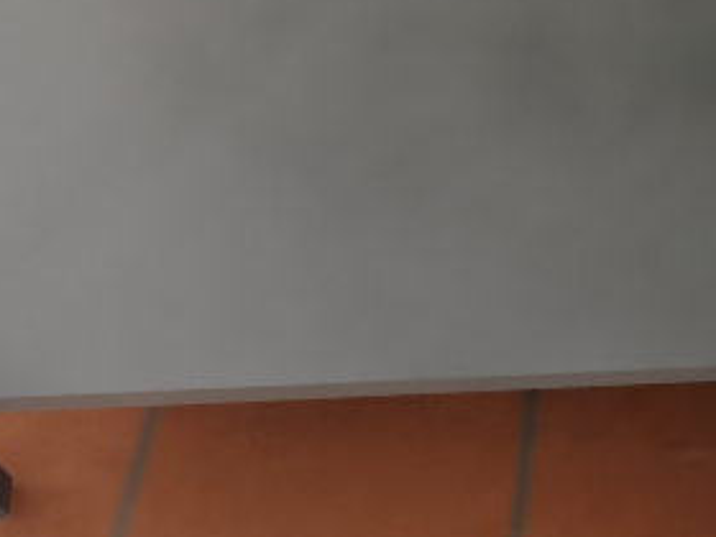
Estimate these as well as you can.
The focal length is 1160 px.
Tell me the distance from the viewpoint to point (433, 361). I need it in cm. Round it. 74 cm
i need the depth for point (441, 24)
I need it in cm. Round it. 87 cm
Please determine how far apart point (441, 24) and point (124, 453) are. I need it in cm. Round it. 42 cm
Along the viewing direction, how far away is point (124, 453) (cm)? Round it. 94 cm
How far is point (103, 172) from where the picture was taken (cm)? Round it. 82 cm
